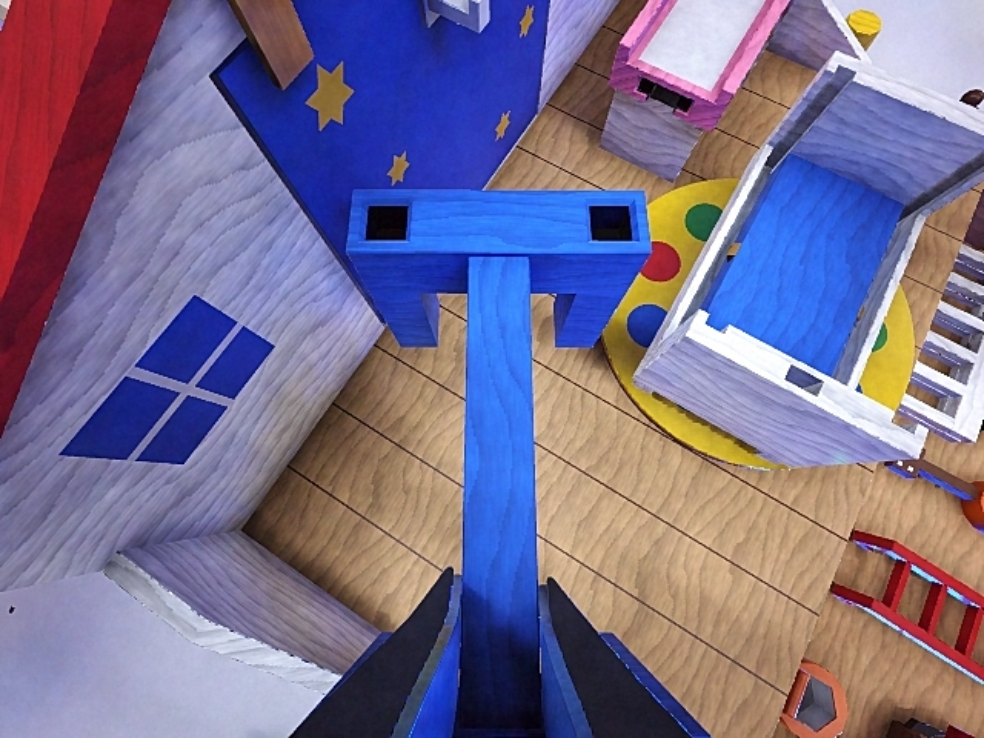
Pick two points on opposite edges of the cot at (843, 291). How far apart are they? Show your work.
Physical size: about 12.8 cm
Edge pixels: (755, 454), (950, 97)
Apparent size = sqrt((950 - 755)^2 + (454 - 97)^2) = 407 px
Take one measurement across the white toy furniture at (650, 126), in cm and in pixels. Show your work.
Physical size: about 4.0 cm
Edge pixels: (610, 106), (693, 147)
Apparent size = sqrt((693 - 610)^2 + (147 - 106)^2) = 93 px
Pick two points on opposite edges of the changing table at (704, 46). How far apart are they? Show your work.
Physical size: about 4.6 cm
Edge pixels: (642, 10), (747, 71)
Apparent size = sqrt((747 - 642)^2 + (71 - 10)^2) = 121 px
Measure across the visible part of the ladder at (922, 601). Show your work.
Physical size: about 3.3 cm
Edge pixels: (904, 633), (941, 570)
Apparent size = sqrt((941 - 904)^2 + (633 - 570)^2) = 73 px
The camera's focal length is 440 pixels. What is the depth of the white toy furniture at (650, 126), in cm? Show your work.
Distance from the camera = focal length * physical size / apparent size = 440 * 4.0 / 93 = 18.9 cm
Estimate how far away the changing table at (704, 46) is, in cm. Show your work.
Distance from the camera = focal length * physical size / apparent size = 440 * 4.6 / 121 = 16.7 cm
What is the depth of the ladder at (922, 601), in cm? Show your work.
Distance from the camera = focal length * physical size / apparent size = 440 * 3.3 / 73 = 19.9 cm
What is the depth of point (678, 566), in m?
0.167
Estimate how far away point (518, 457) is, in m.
0.088
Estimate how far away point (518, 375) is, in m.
0.093
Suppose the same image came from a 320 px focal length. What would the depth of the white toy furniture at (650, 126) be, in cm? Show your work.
Distance from the camera = focal length * physical size / apparent size = 320 * 4.0 / 93 = 13.8 cm
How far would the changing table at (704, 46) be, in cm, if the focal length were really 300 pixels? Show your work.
Distance from the camera = focal length * physical size / apparent size = 300 * 4.6 / 121 = 11.4 cm
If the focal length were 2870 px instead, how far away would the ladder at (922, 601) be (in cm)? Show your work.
Distance from the camera = focal length * physical size / apparent size = 2870 * 3.3 / 73 = 129.7 cm
